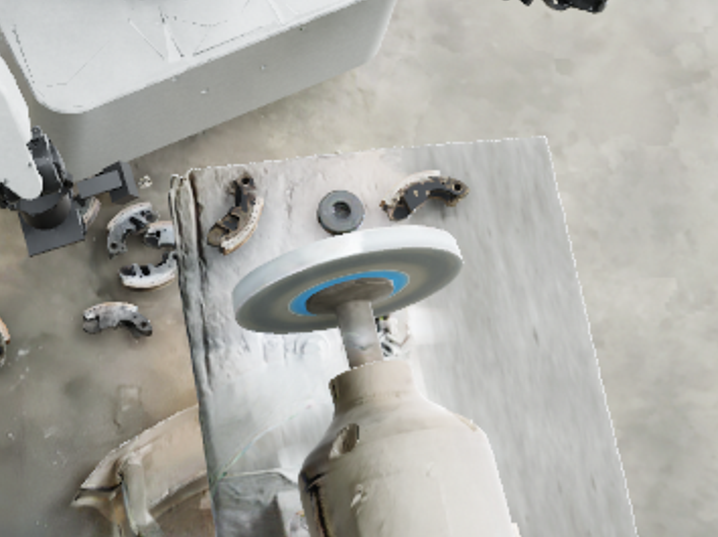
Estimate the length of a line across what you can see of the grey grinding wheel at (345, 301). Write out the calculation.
True size ≈ 20.1 cm
Edge pixels: (241, 327), (460, 273)
Apparent size = sqrt((460 - 241)^2 + (327 - 273)^2) = 226 px
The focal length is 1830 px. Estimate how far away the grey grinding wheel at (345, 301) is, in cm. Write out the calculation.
Distance from the camera = focal length * true size / apparent size = 1830 * 20.1 / 226 = 162.8 cm
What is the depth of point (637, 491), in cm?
223.0
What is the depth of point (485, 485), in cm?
150.6
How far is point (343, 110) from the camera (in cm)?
241.4
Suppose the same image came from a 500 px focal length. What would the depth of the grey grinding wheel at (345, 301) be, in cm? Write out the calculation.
Distance from the camera = focal length * true size / apparent size = 500 * 20.1 / 226 = 44.5 cm
